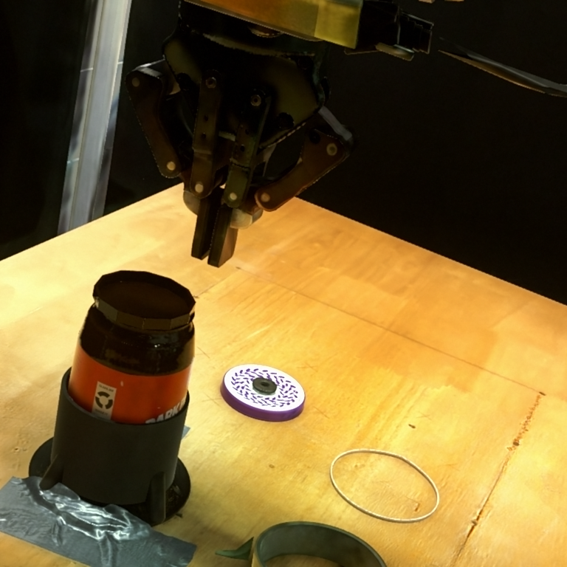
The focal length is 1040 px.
* **the black holder near (103, 463) depth from viewpoint:** 617 mm.
* **depth margin the rubber band near (374, 452) over the dark brown container near (144, 357):** 172 mm.
* **depth to pixel (1, 55):** 1185 mm.
* **pixel (557, 40) z distance from camera:** 1121 mm.
* **sensor-to-pixel (495, 252) distance:** 1224 mm.
* **pixel (462, 125) camera range:** 1184 mm.
